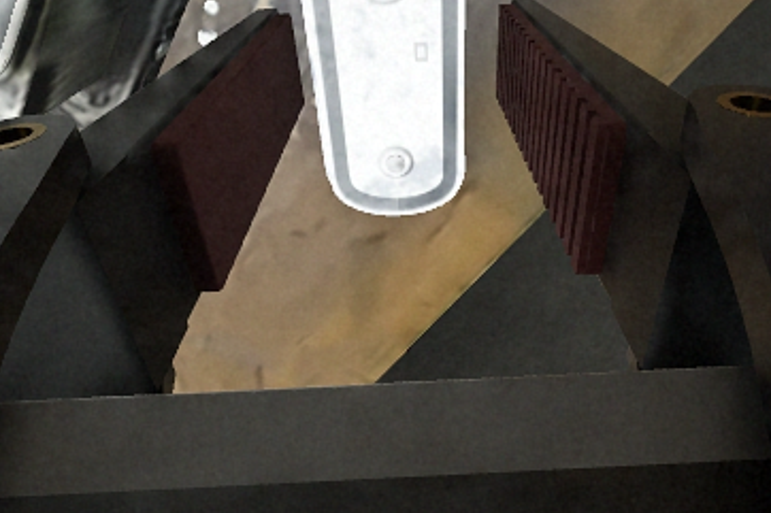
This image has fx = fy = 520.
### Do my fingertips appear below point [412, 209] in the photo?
No.

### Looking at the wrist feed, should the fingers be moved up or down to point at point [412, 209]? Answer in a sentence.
Per the wrist feed, pointing the jaws at point [412, 209] needs a move down.

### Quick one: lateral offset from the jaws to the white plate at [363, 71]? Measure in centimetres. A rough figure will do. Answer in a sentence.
The lateral shift required before the jaws line up with the white plate at [363, 71] is 1 centimeter left.

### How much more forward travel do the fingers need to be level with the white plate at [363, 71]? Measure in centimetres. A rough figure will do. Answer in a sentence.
The axial distance from the jaws to the white plate at [363, 71] is 1 centimeter.

